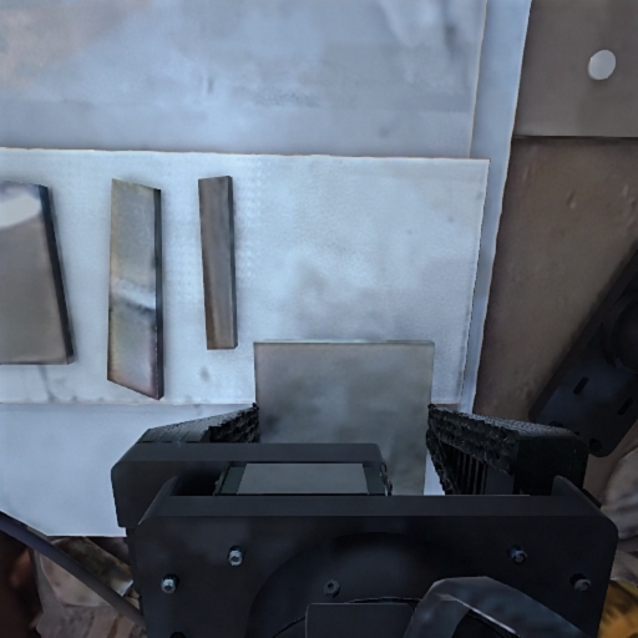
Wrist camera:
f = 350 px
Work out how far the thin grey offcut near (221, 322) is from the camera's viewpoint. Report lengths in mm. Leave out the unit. 220
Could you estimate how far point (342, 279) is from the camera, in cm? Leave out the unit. 22.3
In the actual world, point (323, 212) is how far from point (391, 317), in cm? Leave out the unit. 8.0
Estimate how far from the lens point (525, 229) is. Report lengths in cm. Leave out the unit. 25.0
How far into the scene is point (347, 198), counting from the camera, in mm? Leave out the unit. 211
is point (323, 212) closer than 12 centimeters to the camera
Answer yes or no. No
